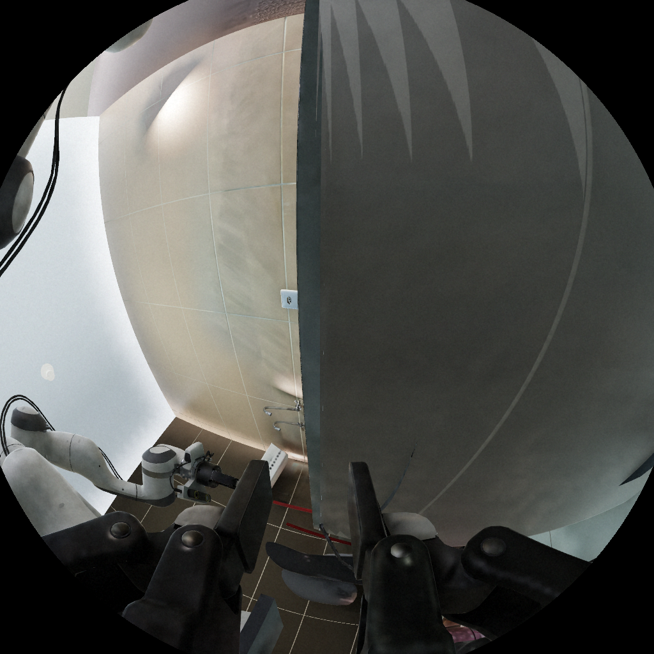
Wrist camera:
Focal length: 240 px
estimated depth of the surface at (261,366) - 1.245 metres
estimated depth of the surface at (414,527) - 0.043 metres
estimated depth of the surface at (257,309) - 1.064 metres
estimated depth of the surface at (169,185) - 0.837 metres
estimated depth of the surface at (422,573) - 0.025 metres
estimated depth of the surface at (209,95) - 0.592 metres
